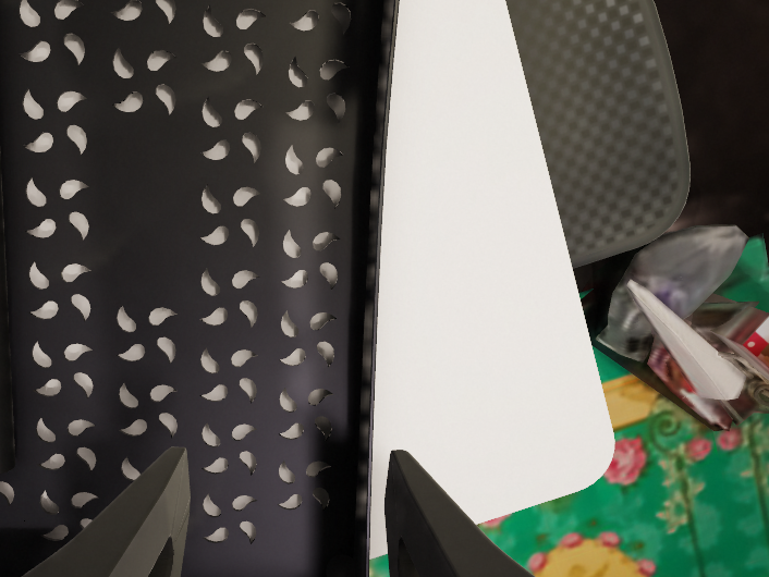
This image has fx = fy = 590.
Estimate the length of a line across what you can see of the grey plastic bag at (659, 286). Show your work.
Physical size ≈ 25.3 cm
Endpoints: (603, 343), (723, 224)
Size in the image = √((723 − 603)² + (343 − 224)²) = 169 px
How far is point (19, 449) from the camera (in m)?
0.26
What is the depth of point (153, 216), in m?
0.24
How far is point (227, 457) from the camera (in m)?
0.26
